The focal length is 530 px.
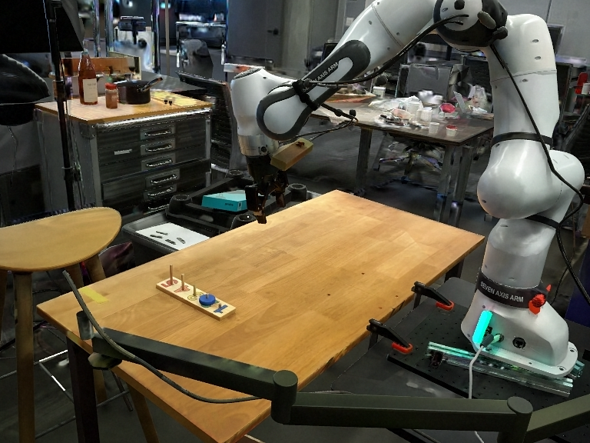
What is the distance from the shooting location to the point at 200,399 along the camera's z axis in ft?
1.836

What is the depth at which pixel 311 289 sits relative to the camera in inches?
53.06

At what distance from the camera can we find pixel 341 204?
1.923 m

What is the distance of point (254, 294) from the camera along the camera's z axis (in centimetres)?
130.8

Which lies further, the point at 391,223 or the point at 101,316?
the point at 391,223

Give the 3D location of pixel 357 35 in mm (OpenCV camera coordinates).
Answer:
(118, -351, 1002)

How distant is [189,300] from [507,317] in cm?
69.1

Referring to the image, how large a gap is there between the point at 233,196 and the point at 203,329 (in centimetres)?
127.6

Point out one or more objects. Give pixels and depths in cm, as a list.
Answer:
- stool (74, 245): 141.7 cm
- pot (134, 94): 251.2 cm
- wine bottle (90, 94): 245.1 cm
- spice jar (108, 87): 239.4 cm

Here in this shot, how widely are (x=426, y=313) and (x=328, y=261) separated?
33.5 centimetres

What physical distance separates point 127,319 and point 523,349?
82.4 centimetres

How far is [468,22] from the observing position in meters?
0.889

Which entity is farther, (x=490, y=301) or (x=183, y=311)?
(x=183, y=311)

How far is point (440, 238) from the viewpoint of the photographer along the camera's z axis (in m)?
1.708

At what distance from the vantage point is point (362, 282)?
1.400 metres

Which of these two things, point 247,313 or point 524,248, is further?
point 247,313

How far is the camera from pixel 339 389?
100.4 cm

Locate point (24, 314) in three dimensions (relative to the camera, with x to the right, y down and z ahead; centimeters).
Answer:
(-68.2, 23.5, 133.5)
